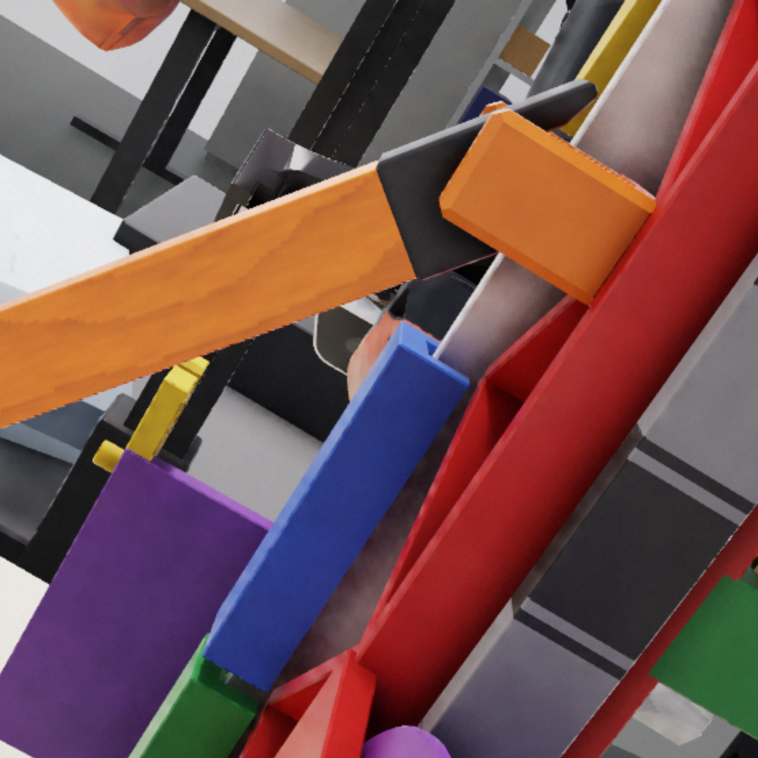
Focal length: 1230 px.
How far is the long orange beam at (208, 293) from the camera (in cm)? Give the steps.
Actual span ~ 1.3 cm
Edge pixels: (186, 234), (228, 345)
Span in the image = sqrt((228 - 186)**2 + (345 - 234)**2) = 119 px
Distance = focal length * actual span / span in the image = 1230 * 1.3 / 119 = 13.4 cm
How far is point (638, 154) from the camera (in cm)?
14.5
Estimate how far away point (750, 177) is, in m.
0.114
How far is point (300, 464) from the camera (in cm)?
87.1
